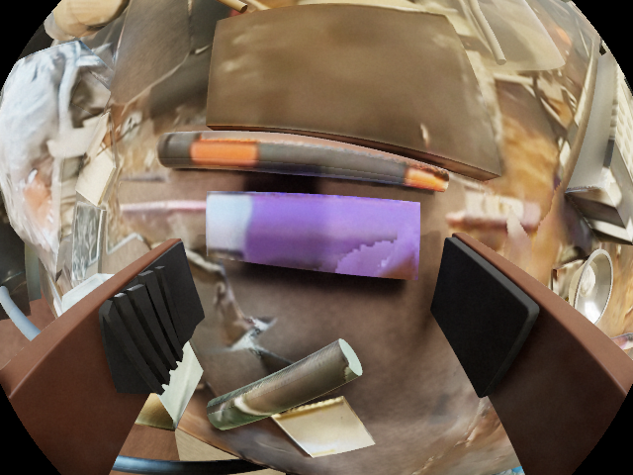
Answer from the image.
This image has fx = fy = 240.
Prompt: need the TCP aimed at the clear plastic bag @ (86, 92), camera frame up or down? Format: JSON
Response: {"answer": "up"}

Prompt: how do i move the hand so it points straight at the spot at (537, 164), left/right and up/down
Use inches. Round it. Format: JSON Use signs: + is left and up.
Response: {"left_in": -4, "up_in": 2}

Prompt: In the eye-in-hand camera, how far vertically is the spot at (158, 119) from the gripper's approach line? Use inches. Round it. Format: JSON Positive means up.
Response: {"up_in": 2}

